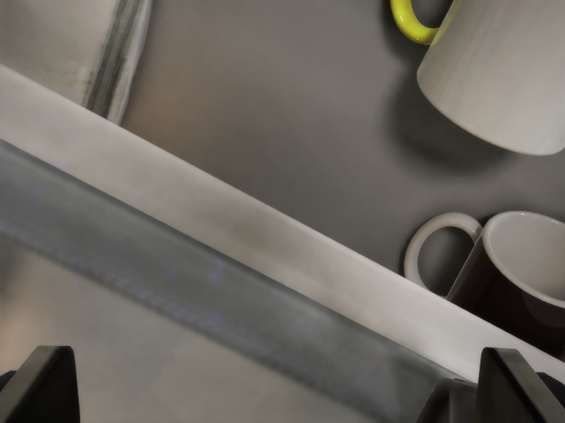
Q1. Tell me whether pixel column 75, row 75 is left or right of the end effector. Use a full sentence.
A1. Measured against the claw, pixel column 75, row 75 lies left.

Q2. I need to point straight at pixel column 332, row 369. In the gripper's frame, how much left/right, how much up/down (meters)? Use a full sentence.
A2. To center pixel column 332, row 369 on the tool axis, the gripper moves 0.020 meters right and 0.047 meters down.

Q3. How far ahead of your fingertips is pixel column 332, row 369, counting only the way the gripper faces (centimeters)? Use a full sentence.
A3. Counting only the direction the gripper points, pixel column 332, row 369 is ahead of the jaw tips by 7.6 centimeters.

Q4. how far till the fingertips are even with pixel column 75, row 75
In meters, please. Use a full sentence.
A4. The along-axis distance from the fingertips to pixel column 75, row 75 works out to 0.219 meters.

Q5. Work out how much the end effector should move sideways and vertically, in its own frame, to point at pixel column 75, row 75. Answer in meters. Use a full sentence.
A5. To line the gripper up with pixel column 75, row 75 in its own frame, it should move 0.114 meters left and 0.054 meters up.

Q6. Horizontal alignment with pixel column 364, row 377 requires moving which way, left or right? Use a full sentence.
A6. To grasp pixel column 364, row 377, the jaws have to slide right.

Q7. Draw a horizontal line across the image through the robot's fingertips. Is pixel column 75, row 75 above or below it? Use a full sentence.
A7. Pixel column 75, row 75 appears above the robot's fingertips in the image.

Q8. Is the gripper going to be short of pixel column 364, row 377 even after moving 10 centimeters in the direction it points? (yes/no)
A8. no

